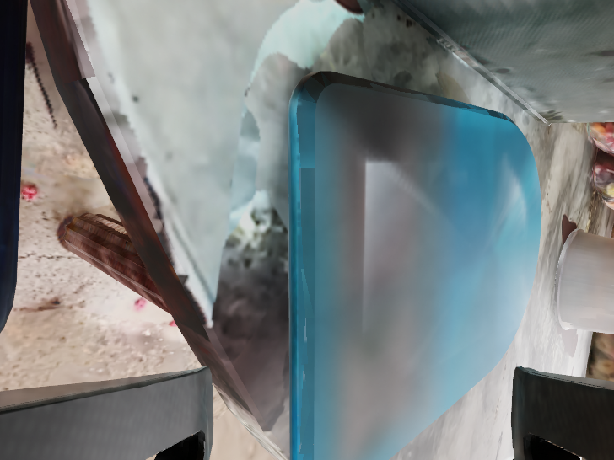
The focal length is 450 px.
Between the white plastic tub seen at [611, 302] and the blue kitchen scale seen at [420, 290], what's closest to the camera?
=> Looks like the blue kitchen scale.
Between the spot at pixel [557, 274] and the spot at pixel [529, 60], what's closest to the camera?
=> Looks like the spot at pixel [529, 60].
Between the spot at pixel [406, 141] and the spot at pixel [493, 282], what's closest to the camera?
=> Looks like the spot at pixel [406, 141].
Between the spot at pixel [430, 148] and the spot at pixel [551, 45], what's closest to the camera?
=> Looks like the spot at pixel [430, 148].
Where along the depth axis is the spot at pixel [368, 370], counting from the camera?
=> Depth: 166 millimetres.
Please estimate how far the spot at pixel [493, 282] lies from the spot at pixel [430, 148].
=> 98 millimetres
